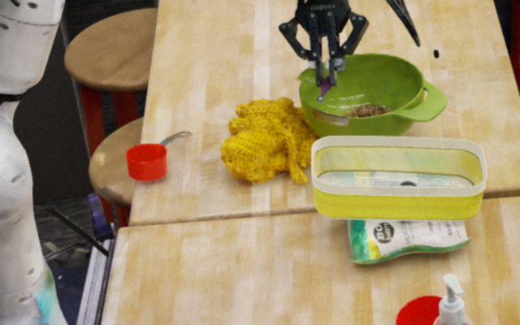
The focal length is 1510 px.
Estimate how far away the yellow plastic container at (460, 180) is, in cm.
207.1
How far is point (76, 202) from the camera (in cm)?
400.3
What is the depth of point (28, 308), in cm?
198.5
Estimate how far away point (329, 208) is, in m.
2.027
